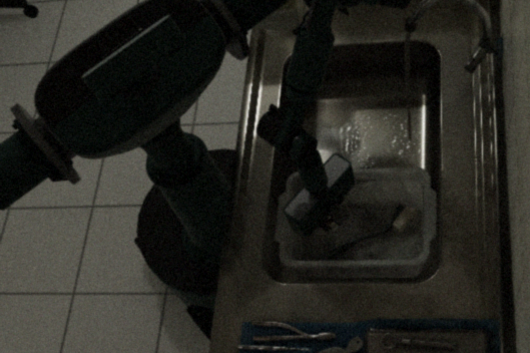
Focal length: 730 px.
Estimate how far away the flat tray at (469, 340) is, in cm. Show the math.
Real size ≈ 21.0 cm
Edges: (364, 346), (487, 346)
Apparent size = 487 - 364 = 123 px
Depth = focal length * real size / apparent size = 730 * 21.0 / 123 = 124.6 cm
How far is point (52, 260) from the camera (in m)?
2.544
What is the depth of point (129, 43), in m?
1.047
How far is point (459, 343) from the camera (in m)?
1.249
